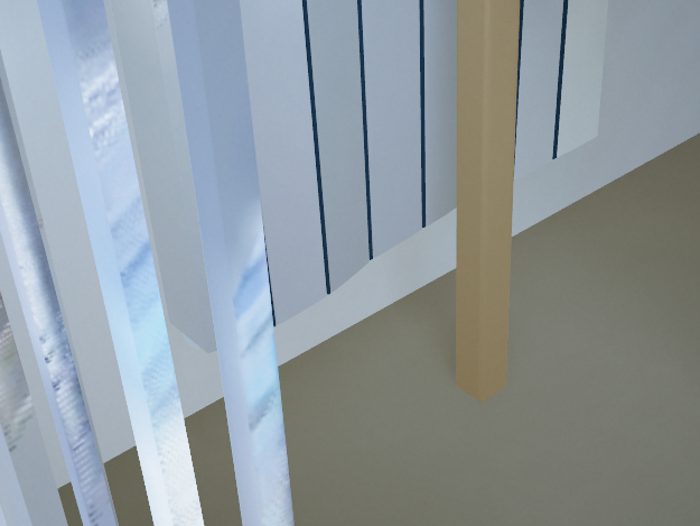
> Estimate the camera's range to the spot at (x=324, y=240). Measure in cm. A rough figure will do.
I'd say 109cm.
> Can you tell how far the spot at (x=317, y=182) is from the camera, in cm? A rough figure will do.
105cm from the camera.
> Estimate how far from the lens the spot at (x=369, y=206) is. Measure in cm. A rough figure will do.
I'd estimate 114cm.
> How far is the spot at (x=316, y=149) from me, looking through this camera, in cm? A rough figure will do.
The spot at (x=316, y=149) sits about 103cm away.
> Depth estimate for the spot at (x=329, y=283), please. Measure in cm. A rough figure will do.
112cm, roughly.
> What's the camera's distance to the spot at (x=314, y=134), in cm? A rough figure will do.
It's 102cm away.
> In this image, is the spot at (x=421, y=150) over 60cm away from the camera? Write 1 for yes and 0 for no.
1
